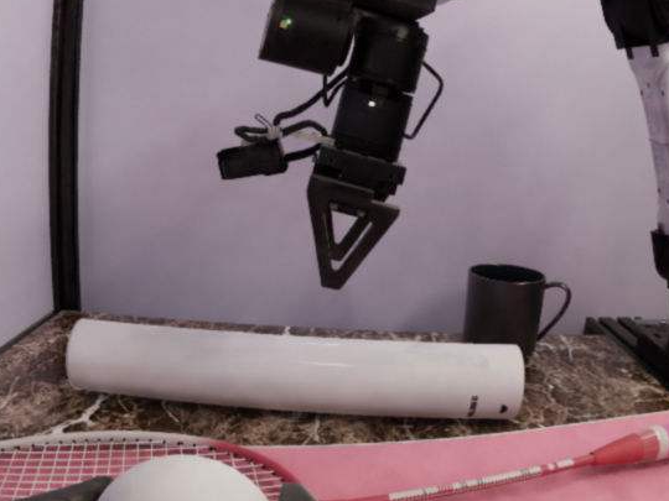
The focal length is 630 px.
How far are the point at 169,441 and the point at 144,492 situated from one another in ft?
1.143

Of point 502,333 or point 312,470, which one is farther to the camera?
point 502,333

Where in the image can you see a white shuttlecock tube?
(208,377)

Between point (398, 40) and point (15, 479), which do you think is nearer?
point (15, 479)

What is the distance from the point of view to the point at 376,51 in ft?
1.496

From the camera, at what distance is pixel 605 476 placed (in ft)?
1.234

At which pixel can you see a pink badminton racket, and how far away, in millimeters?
(10, 447), 359 millimeters

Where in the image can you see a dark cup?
[506,316]

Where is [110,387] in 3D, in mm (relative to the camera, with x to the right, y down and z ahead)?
(-194, 121, 516)

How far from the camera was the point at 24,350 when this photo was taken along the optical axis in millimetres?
613

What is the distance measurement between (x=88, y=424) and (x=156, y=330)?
10.1 cm

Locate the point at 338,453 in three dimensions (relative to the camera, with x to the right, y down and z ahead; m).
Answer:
(0.004, 0.137, 0.410)

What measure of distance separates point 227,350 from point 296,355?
0.058m

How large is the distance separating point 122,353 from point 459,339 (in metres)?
0.401

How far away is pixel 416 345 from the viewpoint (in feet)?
1.721

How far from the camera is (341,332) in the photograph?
0.748m

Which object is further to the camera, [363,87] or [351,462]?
[363,87]

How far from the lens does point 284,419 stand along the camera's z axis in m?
0.519

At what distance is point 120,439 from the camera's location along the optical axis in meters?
0.388

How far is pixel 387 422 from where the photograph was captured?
1.718 feet
